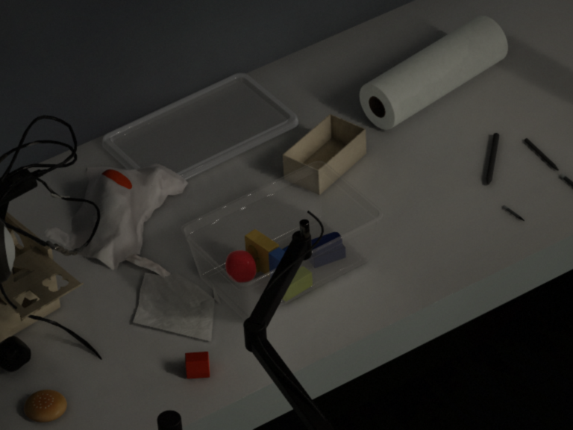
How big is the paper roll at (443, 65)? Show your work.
Actual size: about 32.6 cm
Edge pixels: (365, 113), (502, 30)
Apparent size = sqrt((502 - 365)^2 + (113 - 30)^2) = 160 px
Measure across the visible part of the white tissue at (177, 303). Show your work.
Actual size: about 14.2 cm
Edge pixels: (139, 294), (213, 312)
Apparent size = sqrt((213 - 139)^2 + (312 - 294)^2) = 76 px
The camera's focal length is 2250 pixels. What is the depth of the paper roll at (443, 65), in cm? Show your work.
Distance = focal length * actual size / apparent size = 2250 * 32.6 / 160 = 458.4 cm
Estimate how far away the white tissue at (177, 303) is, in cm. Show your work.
Distance = focal length * actual size / apparent size = 2250 * 14.2 / 76 = 420.4 cm
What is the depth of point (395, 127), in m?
4.324
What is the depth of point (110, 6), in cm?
420.4
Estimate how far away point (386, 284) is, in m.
3.988
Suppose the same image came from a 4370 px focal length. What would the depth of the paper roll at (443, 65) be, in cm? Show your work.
Distance = focal length * actual size / apparent size = 4370 * 32.6 / 160 = 890.4 cm
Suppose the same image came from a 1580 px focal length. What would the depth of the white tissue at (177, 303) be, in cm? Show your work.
Distance = focal length * actual size / apparent size = 1580 * 14.2 / 76 = 295.2 cm
